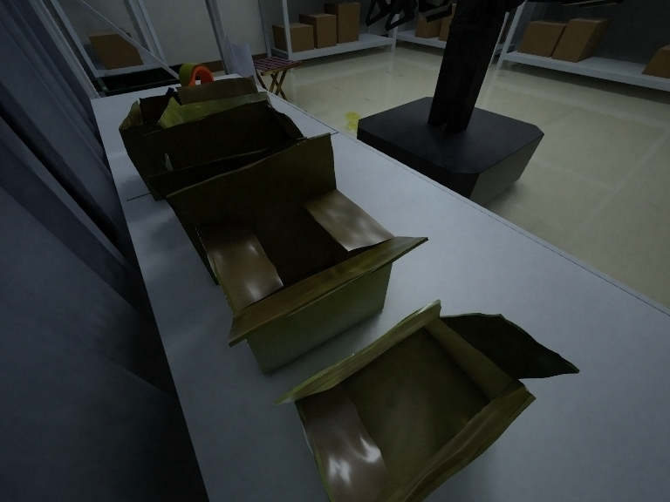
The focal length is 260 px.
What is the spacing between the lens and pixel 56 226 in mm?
320

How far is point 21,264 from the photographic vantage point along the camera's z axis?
0.24m

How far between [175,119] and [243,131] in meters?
0.20

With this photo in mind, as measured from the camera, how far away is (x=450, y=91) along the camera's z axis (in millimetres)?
1054

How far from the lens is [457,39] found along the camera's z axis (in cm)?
92.4

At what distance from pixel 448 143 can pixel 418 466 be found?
108.1 cm

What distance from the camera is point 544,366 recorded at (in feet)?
0.57

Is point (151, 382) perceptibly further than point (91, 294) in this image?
Yes

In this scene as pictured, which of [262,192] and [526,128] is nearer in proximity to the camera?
[262,192]

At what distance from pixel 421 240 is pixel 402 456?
0.597 feet

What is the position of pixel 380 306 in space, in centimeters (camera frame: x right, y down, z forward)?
(5.4, 6.5, 31.0)

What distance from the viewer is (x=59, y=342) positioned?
17.2 cm

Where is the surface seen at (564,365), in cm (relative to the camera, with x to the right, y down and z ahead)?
(14.1, 7.0, 16.1)

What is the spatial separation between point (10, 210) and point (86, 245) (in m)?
0.14

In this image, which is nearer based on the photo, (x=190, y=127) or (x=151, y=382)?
(x=190, y=127)

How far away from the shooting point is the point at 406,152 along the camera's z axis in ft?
3.27

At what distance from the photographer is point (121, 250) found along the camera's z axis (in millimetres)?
483
